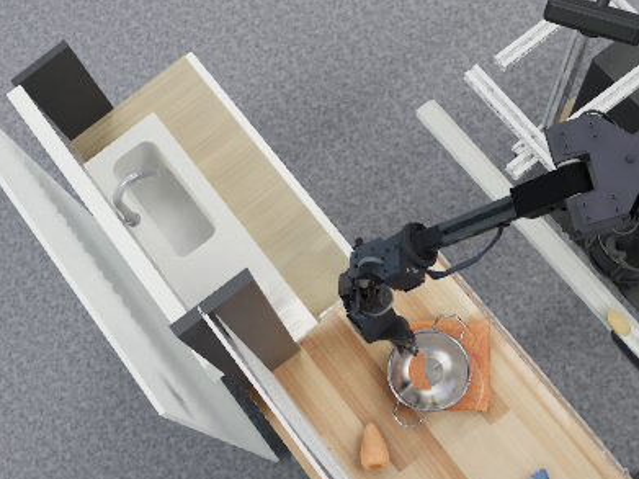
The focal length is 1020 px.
The silver wok style pan at <446, 375> and the spot at pixel <401, 196>: which is further from the camera? Return JSON.

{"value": "spot at pixel <401, 196>"}

The spot at pixel <406, 249> and the spot at pixel <82, 434>: which is further from the camera? Return JSON.

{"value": "spot at pixel <82, 434>"}

The spot at pixel <25, 342>: more than 1.2 meters from the lens or not? Return JSON.

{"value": true}

How far away from the viewer does the spot at pixel <448, 97> sit? I need it in metres. Return JSON.

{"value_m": 1.99}

From where this photo was taken, how far away is the spot at pixel <74, 26>? I need it in metres. Return JSON.

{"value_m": 2.10}

Give me the direct distance from the spot at pixel <82, 434> to the silver wok style pan at <446, 375>. I need it in metres. Return JSON.

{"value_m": 0.89}

From this vantage point, how far off is the spot at pixel <54, 286>? I need it in metres. Return JSON.

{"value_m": 1.96}

